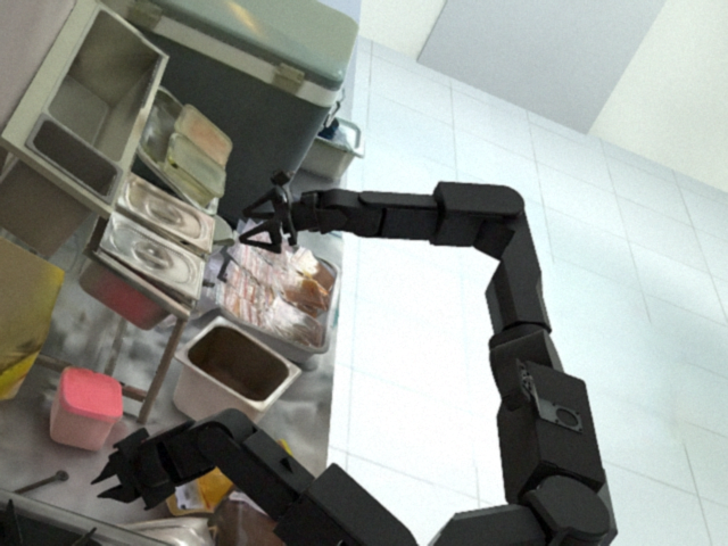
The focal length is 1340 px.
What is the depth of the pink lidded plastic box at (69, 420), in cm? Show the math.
True size ~ 9.9 cm
Edges: (51, 406), (102, 446)
Apparent size = sqrt((102 - 51)**2 + (446 - 406)**2) = 65 px
Depth = focal length * true size / apparent size = 1340 * 9.9 / 65 = 204.1 cm
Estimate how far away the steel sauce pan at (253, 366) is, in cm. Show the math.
True size ~ 17.4 cm
Edges: (180, 348), (268, 408)
Apparent size = sqrt((268 - 180)**2 + (408 - 348)**2) = 107 px
Depth = focal length * true size / apparent size = 1340 * 17.4 / 107 = 217.9 cm
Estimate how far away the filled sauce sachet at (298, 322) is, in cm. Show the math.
True size ~ 9.9 cm
Edges: (276, 308), (321, 337)
Apparent size = sqrt((321 - 276)**2 + (337 - 308)**2) = 54 px
Depth = focal length * true size / apparent size = 1340 * 9.9 / 54 = 245.7 cm
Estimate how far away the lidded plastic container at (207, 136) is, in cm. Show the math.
True size ~ 11.7 cm
Edges: (178, 114), (229, 153)
Apparent size = sqrt((229 - 178)**2 + (153 - 114)**2) = 64 px
Depth = focal length * true size / apparent size = 1340 * 11.7 / 64 = 245.0 cm
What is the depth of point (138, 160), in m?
2.686
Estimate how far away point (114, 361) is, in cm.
214.0
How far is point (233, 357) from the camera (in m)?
2.266
